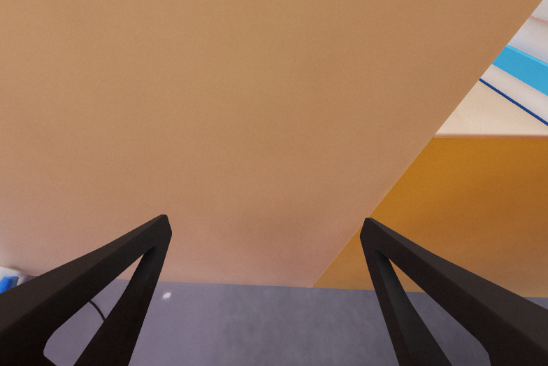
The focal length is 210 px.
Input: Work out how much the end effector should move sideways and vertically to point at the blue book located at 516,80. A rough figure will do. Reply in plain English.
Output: Shift it 11 inches right and 2 inches up.
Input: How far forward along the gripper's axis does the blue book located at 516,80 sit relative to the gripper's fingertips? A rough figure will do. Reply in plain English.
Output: It's 8 inches.
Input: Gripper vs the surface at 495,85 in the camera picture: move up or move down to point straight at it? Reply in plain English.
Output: In the picture, up.
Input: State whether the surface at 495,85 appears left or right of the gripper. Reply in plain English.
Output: I'd say right.
